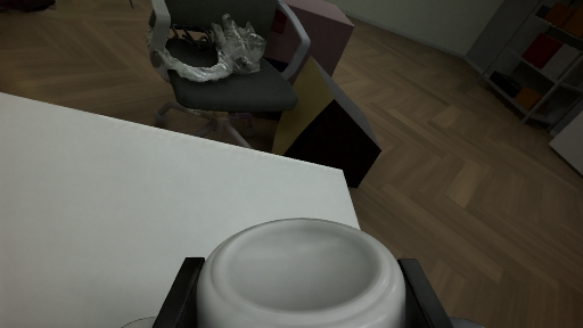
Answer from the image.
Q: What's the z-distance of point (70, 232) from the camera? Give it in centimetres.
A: About 30 cm.
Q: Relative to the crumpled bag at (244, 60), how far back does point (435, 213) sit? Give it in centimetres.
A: Estimated 60 cm.
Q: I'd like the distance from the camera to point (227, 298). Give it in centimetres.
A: 10 cm or so.
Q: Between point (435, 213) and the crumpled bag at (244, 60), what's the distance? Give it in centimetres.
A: ~132 cm
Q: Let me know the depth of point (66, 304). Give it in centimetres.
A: 26 cm, roughly.
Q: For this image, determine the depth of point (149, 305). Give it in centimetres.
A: Somewhere near 28 cm.
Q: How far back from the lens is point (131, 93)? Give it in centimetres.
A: Its depth is about 170 cm.
